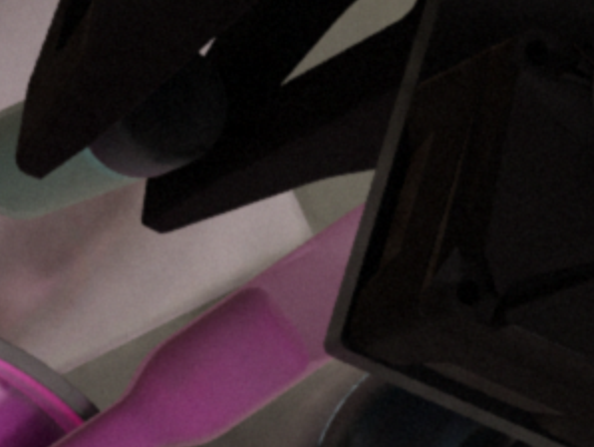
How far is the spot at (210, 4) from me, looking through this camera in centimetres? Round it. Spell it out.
thirty-six centimetres
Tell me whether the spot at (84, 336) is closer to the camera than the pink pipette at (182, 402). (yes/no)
no
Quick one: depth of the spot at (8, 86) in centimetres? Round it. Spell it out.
fifty-three centimetres
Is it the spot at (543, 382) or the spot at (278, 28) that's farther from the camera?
the spot at (278, 28)
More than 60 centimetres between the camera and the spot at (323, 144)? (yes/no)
no
